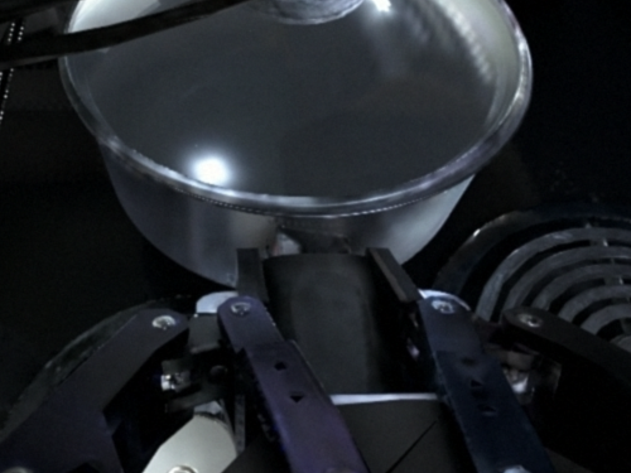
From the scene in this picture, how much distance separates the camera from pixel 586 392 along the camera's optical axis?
0.123 metres

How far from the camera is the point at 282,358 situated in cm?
9.8

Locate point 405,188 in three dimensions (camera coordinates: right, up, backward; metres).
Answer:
(0.027, 0.015, -0.171)

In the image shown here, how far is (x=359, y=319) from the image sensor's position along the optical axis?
0.150m

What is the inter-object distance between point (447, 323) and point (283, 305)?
4.7 cm

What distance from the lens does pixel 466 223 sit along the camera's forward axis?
12.81 inches

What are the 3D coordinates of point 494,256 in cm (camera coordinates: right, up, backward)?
(10.1, -1.2, -32.0)

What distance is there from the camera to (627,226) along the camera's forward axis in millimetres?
338

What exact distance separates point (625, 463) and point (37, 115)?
35.9cm

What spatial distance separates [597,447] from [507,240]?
215 millimetres

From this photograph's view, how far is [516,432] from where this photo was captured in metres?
0.087

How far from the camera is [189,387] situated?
0.118m

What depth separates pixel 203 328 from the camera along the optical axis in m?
0.122

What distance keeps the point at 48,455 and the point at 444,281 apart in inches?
9.70

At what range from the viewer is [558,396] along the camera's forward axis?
129mm

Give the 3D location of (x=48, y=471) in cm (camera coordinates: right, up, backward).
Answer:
(-4.1, -3.6, -7.3)
